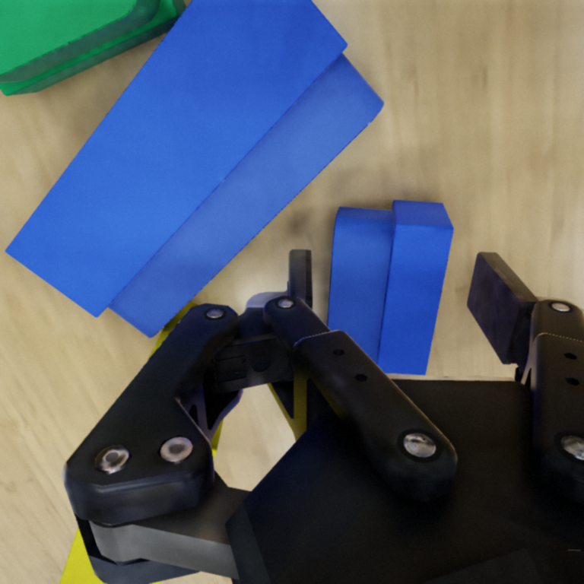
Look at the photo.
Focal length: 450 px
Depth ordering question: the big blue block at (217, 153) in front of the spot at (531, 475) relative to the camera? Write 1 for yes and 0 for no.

0

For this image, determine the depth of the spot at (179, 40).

0.127 m

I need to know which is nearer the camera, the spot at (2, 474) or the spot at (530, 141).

the spot at (530, 141)

